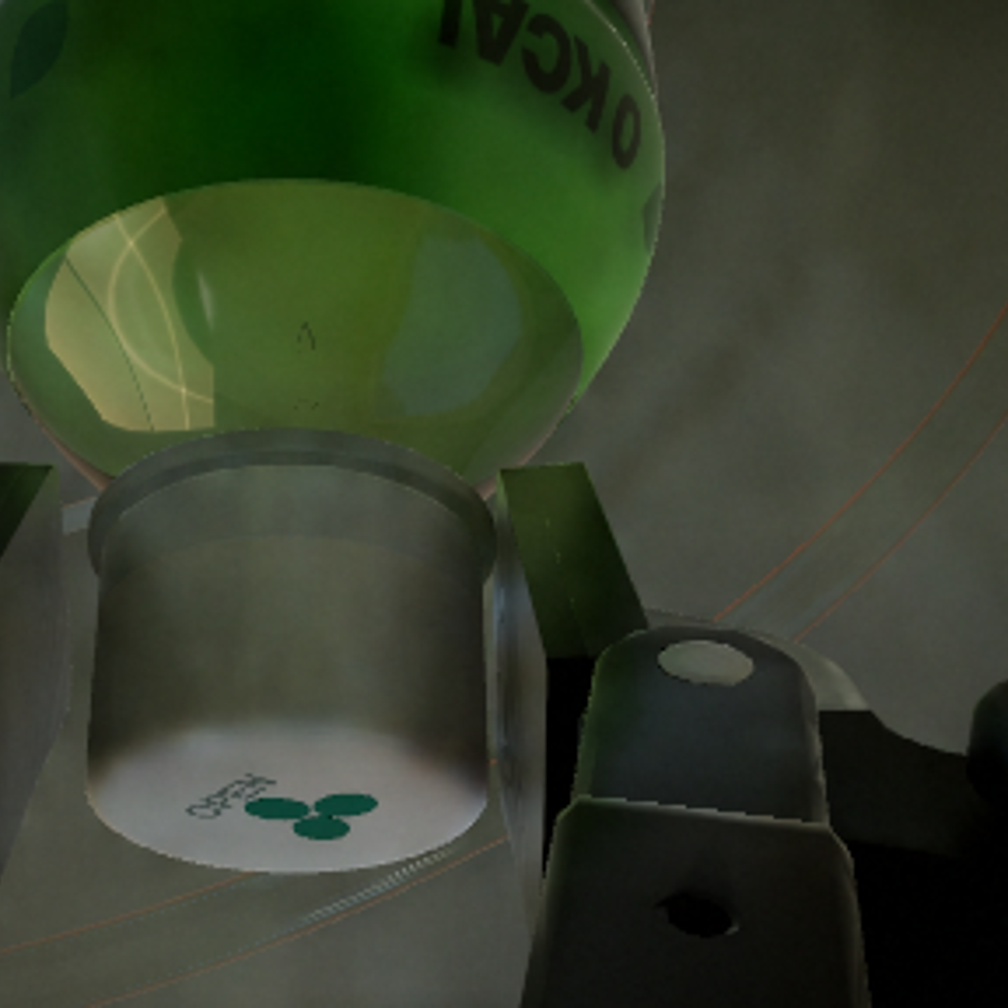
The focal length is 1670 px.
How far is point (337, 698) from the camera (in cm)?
11.2
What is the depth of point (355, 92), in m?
0.123
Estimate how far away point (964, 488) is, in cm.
20.3
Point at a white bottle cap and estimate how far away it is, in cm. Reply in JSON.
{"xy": [204, 687], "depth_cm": 11.2}
